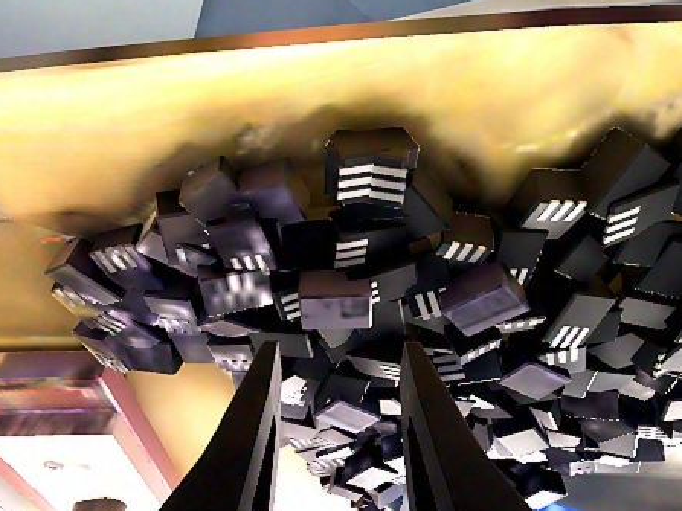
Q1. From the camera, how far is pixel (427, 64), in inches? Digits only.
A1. 4.1

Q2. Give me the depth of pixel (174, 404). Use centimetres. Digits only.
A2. 19.9

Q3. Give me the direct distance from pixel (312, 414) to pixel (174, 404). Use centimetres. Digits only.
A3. 5.3

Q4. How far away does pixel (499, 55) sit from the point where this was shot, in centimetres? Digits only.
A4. 10.3

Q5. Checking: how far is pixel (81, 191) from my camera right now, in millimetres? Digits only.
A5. 125

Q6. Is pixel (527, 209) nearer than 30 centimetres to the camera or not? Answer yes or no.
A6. yes

